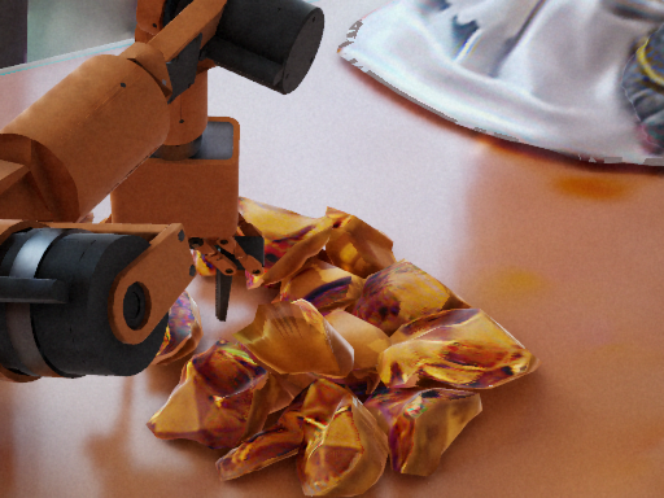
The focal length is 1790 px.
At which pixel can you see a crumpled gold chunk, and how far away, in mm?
(401, 418), 1221 mm

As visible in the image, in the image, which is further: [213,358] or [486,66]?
[486,66]

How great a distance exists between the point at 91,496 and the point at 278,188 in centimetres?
40.9

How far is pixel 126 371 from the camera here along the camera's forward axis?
74.3 centimetres

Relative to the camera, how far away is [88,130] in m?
0.882

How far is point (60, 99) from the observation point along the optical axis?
0.892 metres

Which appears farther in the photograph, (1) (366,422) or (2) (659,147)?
(2) (659,147)

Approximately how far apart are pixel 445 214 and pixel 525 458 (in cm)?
30.6

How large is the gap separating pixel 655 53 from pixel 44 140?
0.904 metres

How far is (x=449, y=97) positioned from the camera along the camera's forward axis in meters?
1.645

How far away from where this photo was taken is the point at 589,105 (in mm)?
1629

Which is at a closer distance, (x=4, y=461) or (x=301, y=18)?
(x=301, y=18)

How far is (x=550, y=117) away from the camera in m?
1.619

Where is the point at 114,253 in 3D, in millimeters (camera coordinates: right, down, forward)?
(-89, 2, 734)

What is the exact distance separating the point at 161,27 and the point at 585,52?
71.6cm

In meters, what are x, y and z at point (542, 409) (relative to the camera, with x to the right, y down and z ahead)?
(0.152, 0.116, 1.294)

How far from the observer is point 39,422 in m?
1.225

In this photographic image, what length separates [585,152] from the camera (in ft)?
5.220
